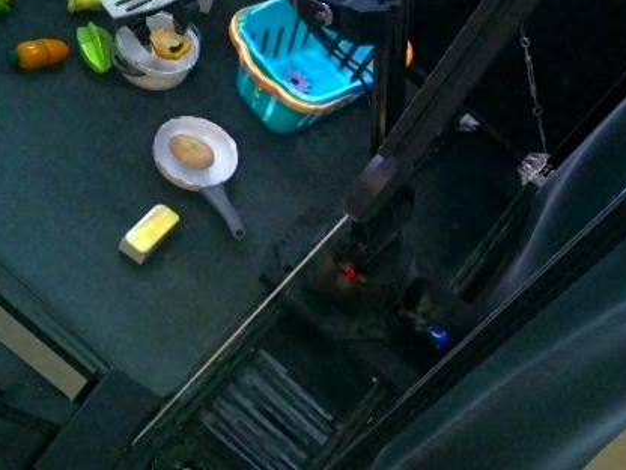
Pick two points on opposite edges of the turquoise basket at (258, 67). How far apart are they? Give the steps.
Real span ≈ 19.4 cm
Opposite edges: (234, 14), (325, 115)
Span in the image = √((325 − 234)² + (115 − 14)²) = 136 px
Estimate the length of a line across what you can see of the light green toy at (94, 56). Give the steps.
Real span ≈ 5.0 cm
Opposite edges: (93, 70), (98, 34)
Span in the image = √((98 − 93)² + (70 − 34)²) = 36 px
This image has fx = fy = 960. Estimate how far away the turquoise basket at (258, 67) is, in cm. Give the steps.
Depth = focal length × real span ÷ span in the image = 960 × 19.4 ÷ 136 = 136.9 cm
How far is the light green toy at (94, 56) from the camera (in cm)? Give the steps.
Depth = focal length × real span ÷ span in the image = 960 × 5.0 ÷ 36 = 133.3 cm
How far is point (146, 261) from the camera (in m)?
1.233
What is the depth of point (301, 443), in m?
1.190
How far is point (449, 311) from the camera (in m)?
1.285
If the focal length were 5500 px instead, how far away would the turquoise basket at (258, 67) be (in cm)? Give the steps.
Depth = focal length × real span ÷ span in the image = 5500 × 19.4 ÷ 136 = 784.6 cm
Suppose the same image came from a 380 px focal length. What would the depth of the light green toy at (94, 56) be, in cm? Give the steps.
Depth = focal length × real span ÷ span in the image = 380 × 5.0 ÷ 36 = 52.8 cm
